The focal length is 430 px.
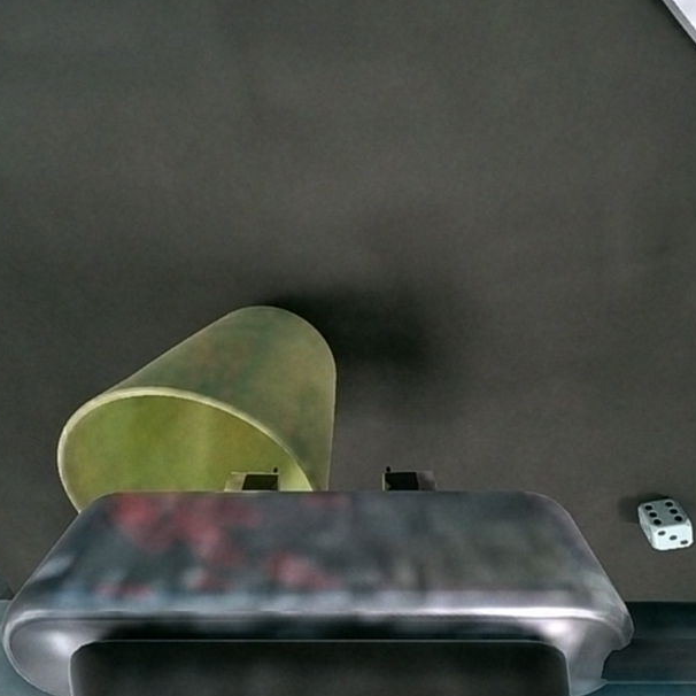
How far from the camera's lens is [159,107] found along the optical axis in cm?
15.3

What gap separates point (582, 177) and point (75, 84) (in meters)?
0.172

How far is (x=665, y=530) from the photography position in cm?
18.6

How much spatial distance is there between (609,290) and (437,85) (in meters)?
0.093

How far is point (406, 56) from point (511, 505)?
0.436ft

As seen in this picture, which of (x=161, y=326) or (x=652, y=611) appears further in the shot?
(x=161, y=326)

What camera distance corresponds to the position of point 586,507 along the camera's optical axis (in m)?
0.207

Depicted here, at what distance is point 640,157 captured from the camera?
0.141m

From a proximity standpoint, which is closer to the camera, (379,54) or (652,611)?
(652,611)

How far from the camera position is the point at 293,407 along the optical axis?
0.118 m

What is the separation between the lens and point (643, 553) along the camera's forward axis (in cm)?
21.6

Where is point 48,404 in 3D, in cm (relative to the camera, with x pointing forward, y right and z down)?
(22.2, -15.3, 3.0)

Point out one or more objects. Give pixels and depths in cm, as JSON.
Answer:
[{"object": "dice", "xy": [660, 530], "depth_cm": 18.7}]

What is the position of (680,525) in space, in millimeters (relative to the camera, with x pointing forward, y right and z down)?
(184, 146, 78)

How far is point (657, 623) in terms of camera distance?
5.8 centimetres

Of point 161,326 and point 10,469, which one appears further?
point 10,469

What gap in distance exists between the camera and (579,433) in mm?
189

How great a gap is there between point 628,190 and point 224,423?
173mm
